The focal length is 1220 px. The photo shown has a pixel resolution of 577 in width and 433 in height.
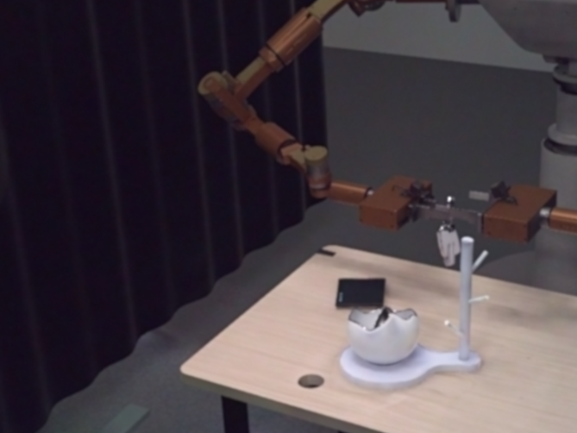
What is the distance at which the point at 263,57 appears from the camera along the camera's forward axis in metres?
2.71

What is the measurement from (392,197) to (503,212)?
0.25 m

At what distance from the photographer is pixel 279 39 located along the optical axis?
2685 millimetres

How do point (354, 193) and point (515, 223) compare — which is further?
point (354, 193)

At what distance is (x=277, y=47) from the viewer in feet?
8.80

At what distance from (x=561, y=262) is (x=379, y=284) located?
647 mm

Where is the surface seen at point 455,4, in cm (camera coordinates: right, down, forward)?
(36.2, -45.8, 267.5)

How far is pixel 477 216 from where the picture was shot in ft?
7.51

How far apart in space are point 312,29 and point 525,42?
0.47m

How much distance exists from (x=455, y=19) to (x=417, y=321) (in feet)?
2.58

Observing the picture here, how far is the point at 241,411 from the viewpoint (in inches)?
92.21

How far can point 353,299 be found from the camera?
248.1 cm

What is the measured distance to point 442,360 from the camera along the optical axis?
2.26 meters

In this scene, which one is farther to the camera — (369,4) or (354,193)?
(369,4)

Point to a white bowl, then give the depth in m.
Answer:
[389, 339], 2.198 m

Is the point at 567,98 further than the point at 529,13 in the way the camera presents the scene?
Yes

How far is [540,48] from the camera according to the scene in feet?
8.94

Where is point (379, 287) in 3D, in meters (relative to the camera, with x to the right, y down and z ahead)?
(0.188, 0.147, 2.516)

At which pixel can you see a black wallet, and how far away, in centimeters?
[367, 292], 250.1 centimeters

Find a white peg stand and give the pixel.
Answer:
(461, 358)

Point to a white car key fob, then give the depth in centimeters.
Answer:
(444,236), 239.4 centimeters
